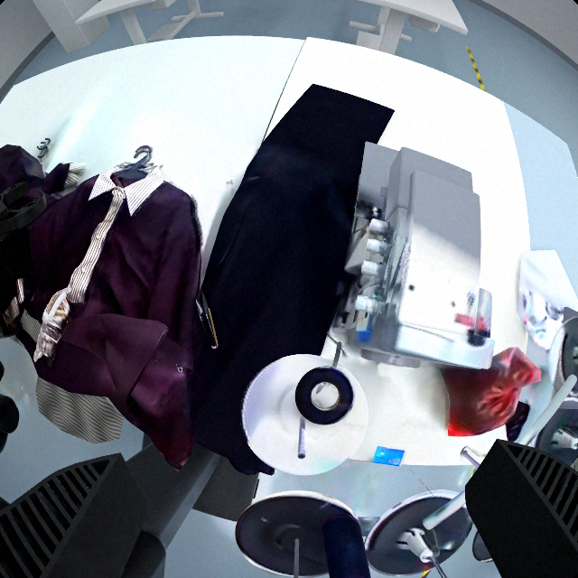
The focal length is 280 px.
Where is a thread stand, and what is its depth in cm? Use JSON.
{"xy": [407, 550], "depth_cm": 19.1}
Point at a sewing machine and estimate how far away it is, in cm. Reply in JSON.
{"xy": [404, 290], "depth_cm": 30.7}
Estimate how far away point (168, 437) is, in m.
0.463
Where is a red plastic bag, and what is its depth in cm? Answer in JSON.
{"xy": [476, 415], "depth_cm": 40.5}
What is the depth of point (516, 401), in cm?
37.0
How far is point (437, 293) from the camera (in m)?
0.306
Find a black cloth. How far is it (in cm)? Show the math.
Location: (300, 219)
Edges: (210, 256), (340, 297)
Size in the image = √((340 - 210)² + (297 - 256)²) = 136 px
Actual size ≈ 26.0 cm
Depth = focal length × actual size / size in the image = 280 × 26.0 / 136 = 53.5 cm
